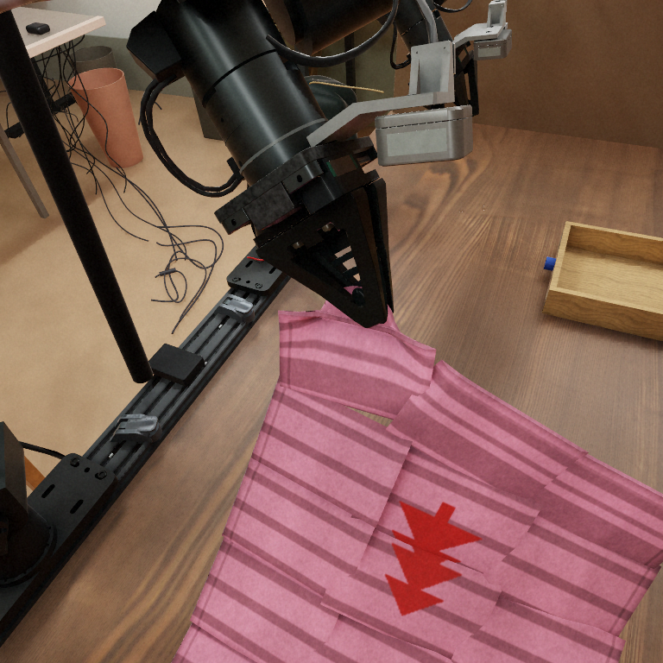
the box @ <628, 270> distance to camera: 0.75 m
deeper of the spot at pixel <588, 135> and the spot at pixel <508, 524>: The spot at pixel <588, 135>
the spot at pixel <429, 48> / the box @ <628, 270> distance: 0.61 m
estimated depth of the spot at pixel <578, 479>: 0.33 m
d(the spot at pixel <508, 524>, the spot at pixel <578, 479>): 0.05 m
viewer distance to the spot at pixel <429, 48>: 0.27 m
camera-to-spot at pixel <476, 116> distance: 1.09 m
